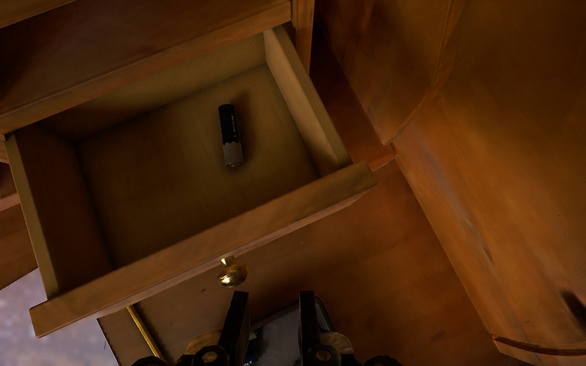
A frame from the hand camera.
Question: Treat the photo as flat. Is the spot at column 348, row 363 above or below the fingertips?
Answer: Below.

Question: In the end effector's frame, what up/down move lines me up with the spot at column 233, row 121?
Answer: Up 7.8 cm.

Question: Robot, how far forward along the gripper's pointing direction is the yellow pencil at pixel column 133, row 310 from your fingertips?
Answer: 20.0 cm.

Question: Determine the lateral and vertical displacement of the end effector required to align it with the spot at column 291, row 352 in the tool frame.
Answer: Right 0.8 cm / down 19.7 cm.

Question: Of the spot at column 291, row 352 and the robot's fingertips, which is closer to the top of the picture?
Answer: The robot's fingertips.

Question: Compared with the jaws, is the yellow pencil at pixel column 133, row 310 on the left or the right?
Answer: Left.

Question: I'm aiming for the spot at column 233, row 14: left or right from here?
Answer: Left.

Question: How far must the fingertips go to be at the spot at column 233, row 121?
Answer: 15.2 cm.

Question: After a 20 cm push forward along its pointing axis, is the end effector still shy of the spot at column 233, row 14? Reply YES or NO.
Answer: NO.

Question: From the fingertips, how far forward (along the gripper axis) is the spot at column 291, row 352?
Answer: 18.1 cm.

